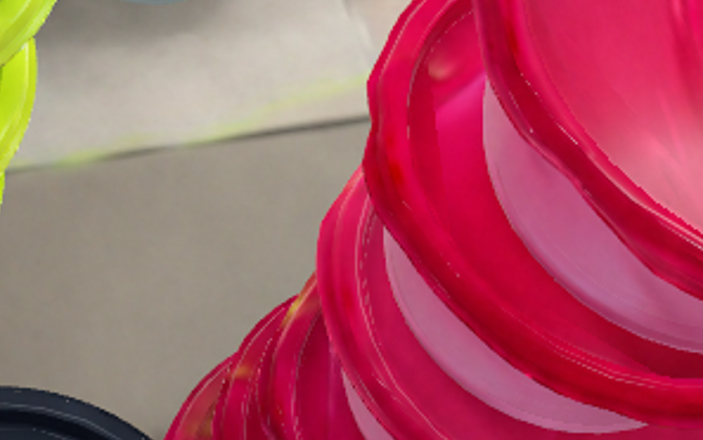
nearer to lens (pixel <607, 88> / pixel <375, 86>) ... pixel <607, 88>
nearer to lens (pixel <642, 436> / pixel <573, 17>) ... pixel <573, 17>
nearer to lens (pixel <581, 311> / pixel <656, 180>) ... pixel <656, 180>
